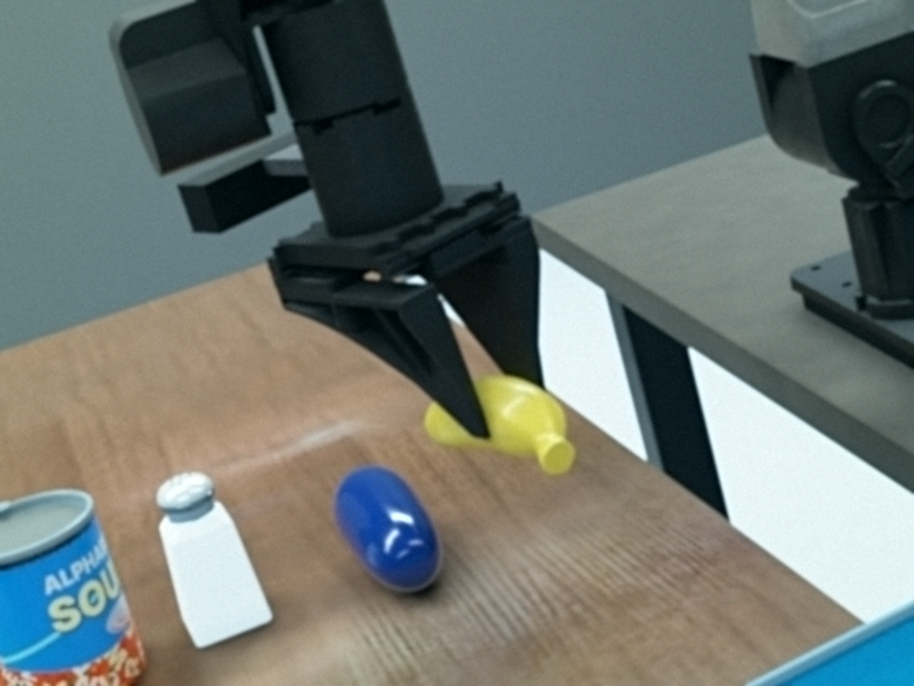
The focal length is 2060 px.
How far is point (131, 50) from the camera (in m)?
0.882
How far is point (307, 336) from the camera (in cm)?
137.8
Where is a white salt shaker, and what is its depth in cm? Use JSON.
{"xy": [203, 569], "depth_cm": 95.5}
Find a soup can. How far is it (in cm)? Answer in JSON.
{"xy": [26, 521], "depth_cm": 95.1}
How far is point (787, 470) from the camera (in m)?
2.801
